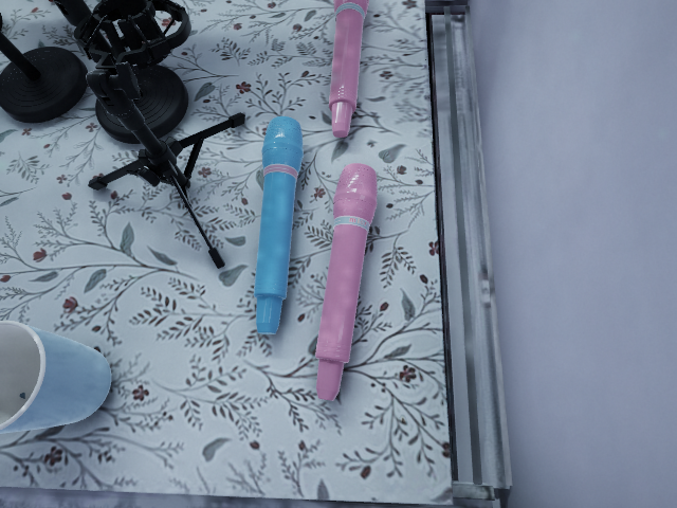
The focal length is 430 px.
[INFO] the spot at [659, 236] camera distance: 8.0 inches
[INFO] lens-to-blue microphone located at [279, 193] distance: 17.4 inches
[INFO] distance between the pink microphone located at [343, 284] and the black tripod stand located at [122, 87]: 9.7 inches
[INFO] camera range to the black tripod stand located at [122, 87]: 13.0 inches
[INFO] the spot at [450, 298] depth: 18.5 inches
[INFO] distance camera to the pink microphone located at [343, 284]: 15.9 inches
[INFO] closer to viewer the spot at [422, 16] vs the spot at [441, 469]: The spot at [441, 469]
[INFO] depth of the spot at [376, 21]: 22.2 inches
